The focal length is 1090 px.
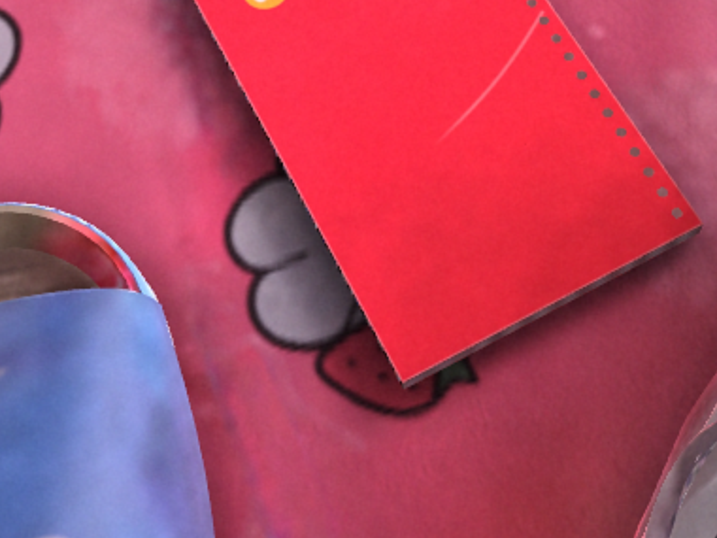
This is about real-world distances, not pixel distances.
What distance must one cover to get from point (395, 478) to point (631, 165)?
0.093m

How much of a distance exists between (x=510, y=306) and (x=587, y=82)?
2.47 inches

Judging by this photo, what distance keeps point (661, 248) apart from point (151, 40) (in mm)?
142

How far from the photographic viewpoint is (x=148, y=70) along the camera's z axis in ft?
0.942

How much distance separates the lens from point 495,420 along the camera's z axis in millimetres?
245

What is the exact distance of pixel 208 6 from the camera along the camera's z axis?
0.938 feet

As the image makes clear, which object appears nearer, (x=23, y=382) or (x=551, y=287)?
(x=23, y=382)

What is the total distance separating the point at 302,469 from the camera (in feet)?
0.803

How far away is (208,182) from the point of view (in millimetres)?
273

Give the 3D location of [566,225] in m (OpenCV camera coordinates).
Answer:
(0.049, -0.010, 0.254)

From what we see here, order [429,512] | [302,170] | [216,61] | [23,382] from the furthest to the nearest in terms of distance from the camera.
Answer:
1. [216,61]
2. [302,170]
3. [429,512]
4. [23,382]

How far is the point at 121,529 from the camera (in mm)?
198

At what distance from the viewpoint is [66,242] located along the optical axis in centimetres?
25.6

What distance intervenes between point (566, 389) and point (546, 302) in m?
0.020

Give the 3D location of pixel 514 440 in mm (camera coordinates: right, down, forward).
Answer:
(35, 38, 242)

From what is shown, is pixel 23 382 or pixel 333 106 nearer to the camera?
pixel 23 382

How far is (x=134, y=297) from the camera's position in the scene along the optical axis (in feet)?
0.774

